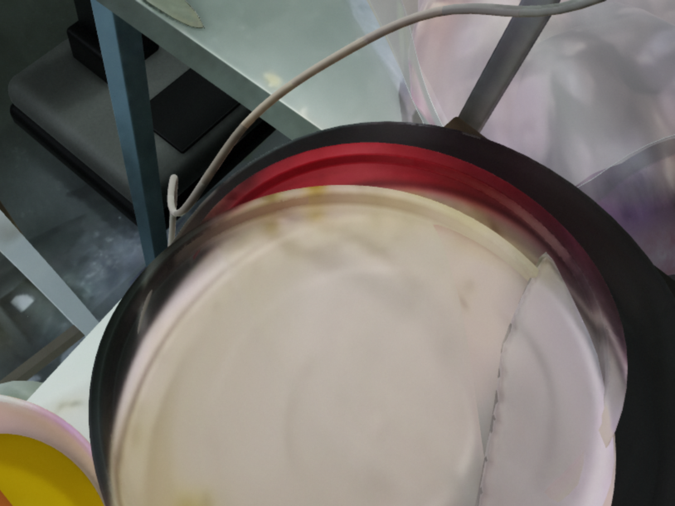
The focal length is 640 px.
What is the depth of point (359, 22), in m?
0.596
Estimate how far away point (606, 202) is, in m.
0.443
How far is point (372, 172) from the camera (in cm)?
35.5
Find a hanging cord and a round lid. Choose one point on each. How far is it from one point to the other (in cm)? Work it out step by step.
Hanging cord: pixel (551, 11), depth ≈ 23.3 cm
Round lid: pixel (361, 360), depth ≈ 30.3 cm
Gap across the image ≈ 14.9 cm
Depth gap = 30.3 − 23.3 = 7.0 cm
Total distance = √(gap across the image² + depth gap²) = √(14.9² + 7.0²) = 16.5 cm
